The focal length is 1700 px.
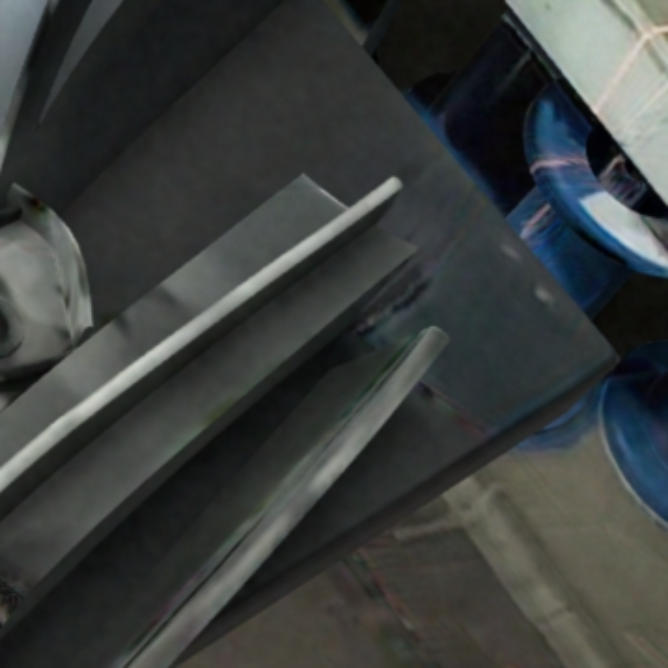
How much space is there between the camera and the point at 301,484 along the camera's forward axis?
1.272 feet

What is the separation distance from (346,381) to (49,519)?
0.110m

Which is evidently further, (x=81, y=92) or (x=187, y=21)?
(x=187, y=21)

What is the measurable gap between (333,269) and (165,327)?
51mm

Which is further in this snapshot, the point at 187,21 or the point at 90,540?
the point at 187,21

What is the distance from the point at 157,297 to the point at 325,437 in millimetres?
54

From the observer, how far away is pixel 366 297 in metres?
0.431

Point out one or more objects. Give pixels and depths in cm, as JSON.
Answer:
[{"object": "dark grey curved plate", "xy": [155, 6], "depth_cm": 43.7}, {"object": "long grey channel", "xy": [178, 392], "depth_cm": 37.7}]

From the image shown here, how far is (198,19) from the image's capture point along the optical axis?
465 mm

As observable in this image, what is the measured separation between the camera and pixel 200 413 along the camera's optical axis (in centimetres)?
37.5

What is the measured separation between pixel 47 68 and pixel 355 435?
11.3 centimetres

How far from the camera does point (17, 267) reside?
0.403 m

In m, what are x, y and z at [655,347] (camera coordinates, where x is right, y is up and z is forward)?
(0.327, -0.014, 1.749)

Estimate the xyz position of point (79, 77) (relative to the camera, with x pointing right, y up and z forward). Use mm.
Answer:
(-62, 62, 412)

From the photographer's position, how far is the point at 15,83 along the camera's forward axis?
40.5cm

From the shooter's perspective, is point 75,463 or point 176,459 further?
point 176,459

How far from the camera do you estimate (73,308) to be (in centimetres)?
40.3

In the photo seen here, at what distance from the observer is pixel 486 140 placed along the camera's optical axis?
169.5 cm
